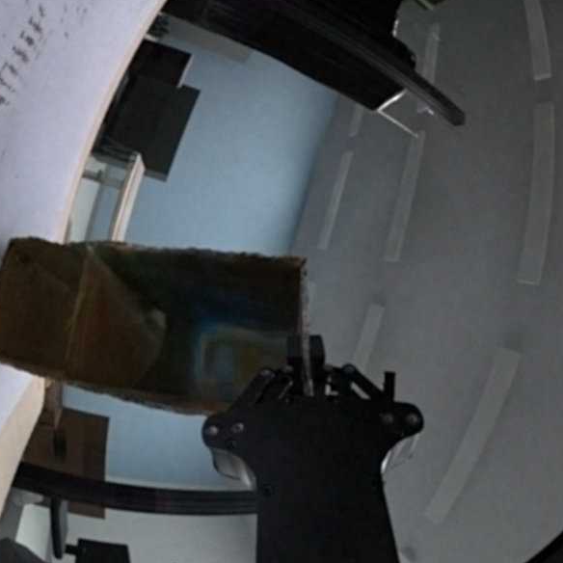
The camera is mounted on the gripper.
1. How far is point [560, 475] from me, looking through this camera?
101.9cm.
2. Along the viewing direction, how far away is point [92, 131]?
40.2cm.
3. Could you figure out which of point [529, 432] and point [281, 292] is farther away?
Point [529, 432].
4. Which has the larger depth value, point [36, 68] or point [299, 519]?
Point [36, 68].
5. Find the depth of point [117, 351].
23.7cm.
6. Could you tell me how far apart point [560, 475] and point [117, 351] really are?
200.9cm.
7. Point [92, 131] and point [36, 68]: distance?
28.3cm.
